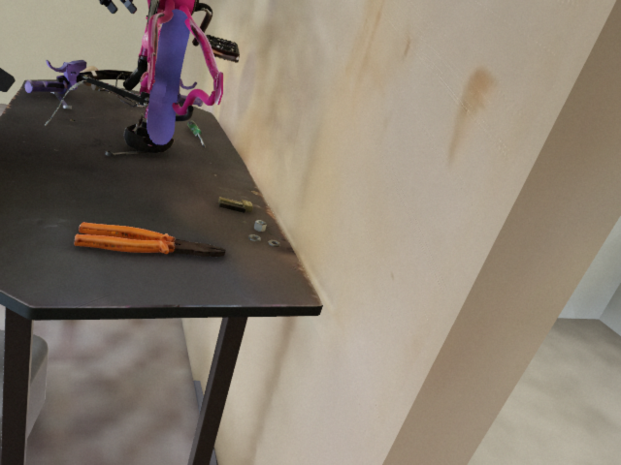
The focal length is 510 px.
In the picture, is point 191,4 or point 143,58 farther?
point 143,58

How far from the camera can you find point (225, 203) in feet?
3.37

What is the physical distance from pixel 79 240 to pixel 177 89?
0.46 m

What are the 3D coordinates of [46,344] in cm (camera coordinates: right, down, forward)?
(-68.7, 29.1, 131.9)

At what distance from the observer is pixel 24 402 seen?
836mm

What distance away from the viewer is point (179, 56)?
1.07 meters

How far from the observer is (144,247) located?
2.560 feet

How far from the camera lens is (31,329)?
2.567ft

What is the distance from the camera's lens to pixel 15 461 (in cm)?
88.7

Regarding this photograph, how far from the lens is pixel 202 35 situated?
1006 mm

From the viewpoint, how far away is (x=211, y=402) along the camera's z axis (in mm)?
971

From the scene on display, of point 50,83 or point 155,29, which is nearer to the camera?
point 155,29

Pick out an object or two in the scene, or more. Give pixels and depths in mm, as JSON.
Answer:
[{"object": "orange handled pliers", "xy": [109, 240], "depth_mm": 762}]

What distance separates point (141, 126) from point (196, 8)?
0.30 meters

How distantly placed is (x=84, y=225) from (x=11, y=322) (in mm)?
179

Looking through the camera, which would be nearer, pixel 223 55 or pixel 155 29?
pixel 155 29

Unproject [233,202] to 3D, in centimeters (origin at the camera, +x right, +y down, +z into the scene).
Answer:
(-15.8, -6.1, 103.9)

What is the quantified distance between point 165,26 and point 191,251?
1.679 ft
